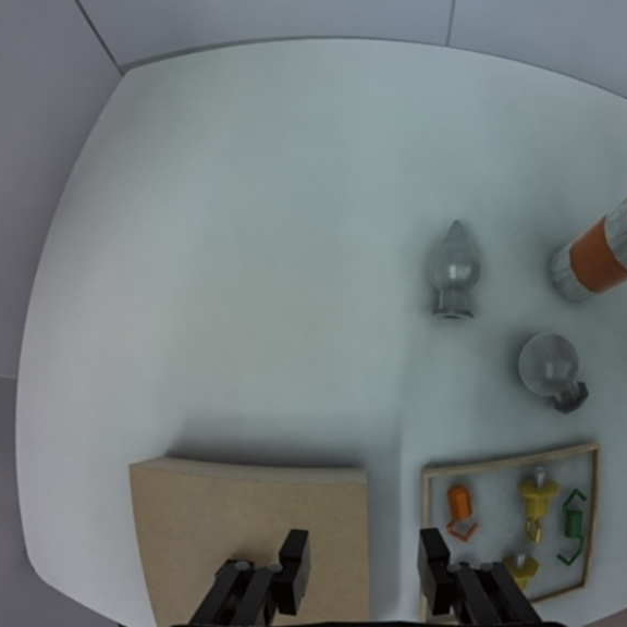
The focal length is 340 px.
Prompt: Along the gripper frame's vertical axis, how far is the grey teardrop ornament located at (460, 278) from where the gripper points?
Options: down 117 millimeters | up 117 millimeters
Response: up 117 millimeters

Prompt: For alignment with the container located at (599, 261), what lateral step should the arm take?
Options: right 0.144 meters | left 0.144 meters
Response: right 0.144 meters

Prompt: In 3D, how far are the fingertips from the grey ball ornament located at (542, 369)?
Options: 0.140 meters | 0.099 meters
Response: 0.140 meters

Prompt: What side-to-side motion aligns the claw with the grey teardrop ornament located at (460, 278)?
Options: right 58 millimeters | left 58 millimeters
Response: right 58 millimeters

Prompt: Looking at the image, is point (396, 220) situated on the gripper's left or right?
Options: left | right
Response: right

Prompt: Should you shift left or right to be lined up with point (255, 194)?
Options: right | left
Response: left

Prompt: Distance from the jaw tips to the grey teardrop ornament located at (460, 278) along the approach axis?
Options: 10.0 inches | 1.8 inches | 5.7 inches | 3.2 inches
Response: 3.2 inches

